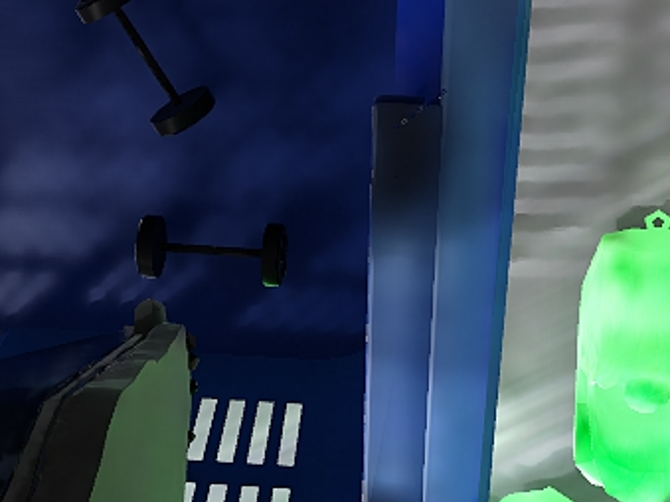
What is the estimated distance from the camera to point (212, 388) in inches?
11.03

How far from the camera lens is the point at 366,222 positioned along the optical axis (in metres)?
0.270

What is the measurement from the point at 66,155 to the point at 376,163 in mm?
178

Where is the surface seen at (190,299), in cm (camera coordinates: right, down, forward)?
(-3.0, 1.0, 28.4)

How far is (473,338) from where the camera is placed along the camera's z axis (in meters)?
0.109

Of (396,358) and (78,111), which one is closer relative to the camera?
(396,358)

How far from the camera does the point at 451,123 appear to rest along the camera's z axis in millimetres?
100

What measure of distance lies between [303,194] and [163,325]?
16.7cm

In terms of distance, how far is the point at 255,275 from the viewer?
0.915 feet

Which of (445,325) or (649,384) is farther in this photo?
(649,384)

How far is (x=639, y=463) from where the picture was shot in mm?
269

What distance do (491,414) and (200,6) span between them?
15.6 centimetres

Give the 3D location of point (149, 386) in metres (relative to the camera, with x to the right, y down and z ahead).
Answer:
(-0.012, 0.009, 0.087)

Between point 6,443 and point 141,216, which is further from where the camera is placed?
point 141,216

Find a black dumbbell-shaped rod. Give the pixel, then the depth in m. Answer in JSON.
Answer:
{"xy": [190, 101], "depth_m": 0.251}

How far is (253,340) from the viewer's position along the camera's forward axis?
11.29 inches

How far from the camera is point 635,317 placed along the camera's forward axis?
255mm

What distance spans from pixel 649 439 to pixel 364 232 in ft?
0.240
